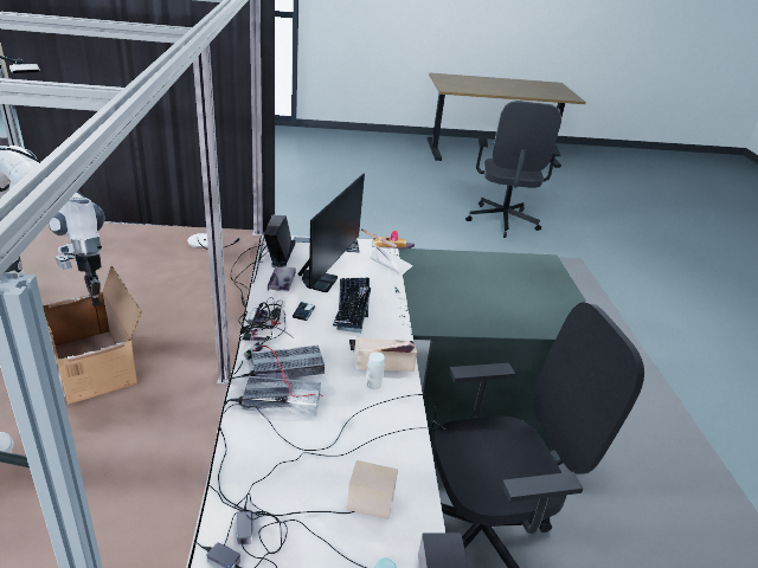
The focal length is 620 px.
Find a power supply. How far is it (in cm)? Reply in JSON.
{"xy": [264, 366], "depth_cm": 230.6}
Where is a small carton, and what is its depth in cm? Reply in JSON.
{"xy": [365, 478], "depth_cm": 181.4}
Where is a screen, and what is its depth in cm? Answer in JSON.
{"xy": [338, 227], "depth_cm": 274.0}
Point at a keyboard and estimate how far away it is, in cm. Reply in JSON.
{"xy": [358, 308], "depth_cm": 269.0}
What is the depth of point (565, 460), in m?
2.293
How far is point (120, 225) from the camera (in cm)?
320.5
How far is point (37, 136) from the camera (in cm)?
298.1
